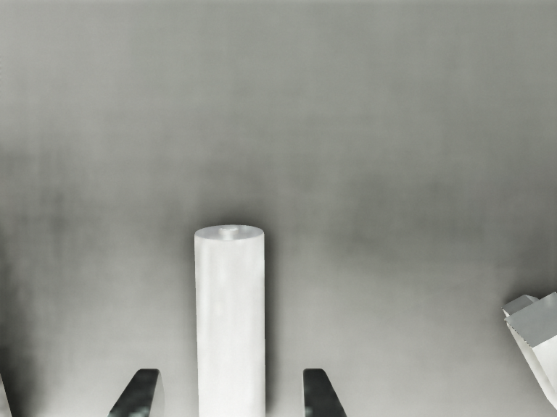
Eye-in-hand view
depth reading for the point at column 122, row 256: 14.7 cm
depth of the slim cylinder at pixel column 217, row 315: 13.5 cm
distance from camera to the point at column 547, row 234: 14.6 cm
